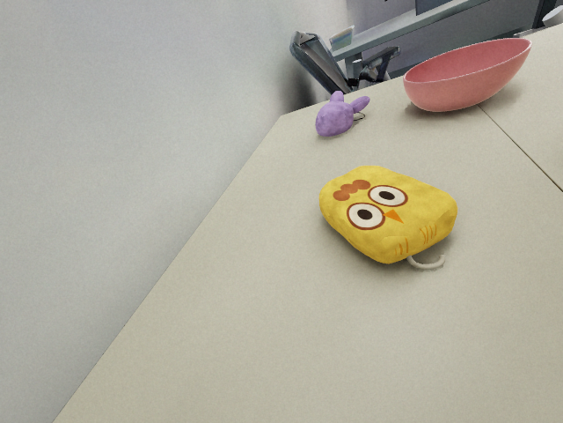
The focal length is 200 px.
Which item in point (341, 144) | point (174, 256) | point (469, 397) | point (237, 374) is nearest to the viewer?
point (469, 397)

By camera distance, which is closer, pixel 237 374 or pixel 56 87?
pixel 237 374

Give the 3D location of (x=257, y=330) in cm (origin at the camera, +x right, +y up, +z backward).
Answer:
(-2.0, -9.7, -16.7)

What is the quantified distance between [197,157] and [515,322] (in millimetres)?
386

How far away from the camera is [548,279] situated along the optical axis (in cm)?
12.3

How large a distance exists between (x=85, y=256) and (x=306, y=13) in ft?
4.263

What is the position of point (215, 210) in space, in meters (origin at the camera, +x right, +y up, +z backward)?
(-0.112, 0.002, -0.344)

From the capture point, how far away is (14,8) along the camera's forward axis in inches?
7.02

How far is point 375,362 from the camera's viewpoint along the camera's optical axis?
0.410 ft

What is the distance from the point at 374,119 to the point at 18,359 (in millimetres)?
517

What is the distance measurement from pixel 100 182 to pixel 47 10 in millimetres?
167

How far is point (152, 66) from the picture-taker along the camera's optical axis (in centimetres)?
28.5

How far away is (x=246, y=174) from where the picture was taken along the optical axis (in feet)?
1.314

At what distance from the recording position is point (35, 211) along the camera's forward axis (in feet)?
0.592

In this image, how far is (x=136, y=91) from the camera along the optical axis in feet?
0.865

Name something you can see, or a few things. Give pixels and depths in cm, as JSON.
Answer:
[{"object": "pink bowl", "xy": [442, 73], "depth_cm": 34.0}, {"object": "purple plush toy", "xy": [338, 117], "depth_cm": 35.6}, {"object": "yellow plush toy", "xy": [361, 212], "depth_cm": 16.3}]

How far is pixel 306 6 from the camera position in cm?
98.9

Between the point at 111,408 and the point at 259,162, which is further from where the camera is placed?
the point at 259,162
